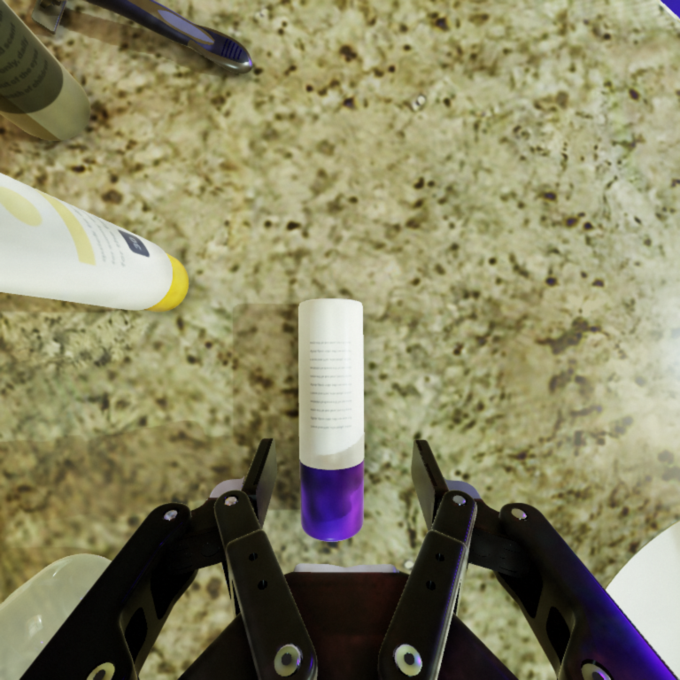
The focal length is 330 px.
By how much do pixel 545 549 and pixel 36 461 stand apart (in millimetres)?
260

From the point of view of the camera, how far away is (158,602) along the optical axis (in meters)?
0.106

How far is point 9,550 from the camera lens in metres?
0.194

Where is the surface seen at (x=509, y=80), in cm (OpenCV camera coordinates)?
(10.3, -15.8, 19.9)

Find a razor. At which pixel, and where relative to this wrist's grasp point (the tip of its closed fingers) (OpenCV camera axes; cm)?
(215, 52), offset (-7.3, -21.9, 1.7)

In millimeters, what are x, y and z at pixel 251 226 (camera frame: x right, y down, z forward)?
(-53, -68, 197)

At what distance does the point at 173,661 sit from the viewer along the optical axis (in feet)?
0.634

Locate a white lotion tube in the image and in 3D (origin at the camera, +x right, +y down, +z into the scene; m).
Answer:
(31, 221), at (-0.095, -0.036, 0.101)

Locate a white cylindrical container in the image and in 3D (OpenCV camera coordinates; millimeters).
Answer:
(322, 431), at (-8, 45, 161)

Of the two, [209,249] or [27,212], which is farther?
[209,249]

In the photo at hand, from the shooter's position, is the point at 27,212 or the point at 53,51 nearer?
the point at 27,212

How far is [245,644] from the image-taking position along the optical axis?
7.8cm

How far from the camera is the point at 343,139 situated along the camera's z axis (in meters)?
0.198

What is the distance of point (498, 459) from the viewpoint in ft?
0.643

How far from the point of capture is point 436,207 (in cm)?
19.8

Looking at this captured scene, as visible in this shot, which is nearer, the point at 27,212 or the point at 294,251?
the point at 27,212

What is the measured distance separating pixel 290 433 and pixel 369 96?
0.208 m

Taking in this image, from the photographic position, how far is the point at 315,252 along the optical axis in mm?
197

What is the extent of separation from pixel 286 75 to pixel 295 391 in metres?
0.191

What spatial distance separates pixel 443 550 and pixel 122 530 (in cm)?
19.4
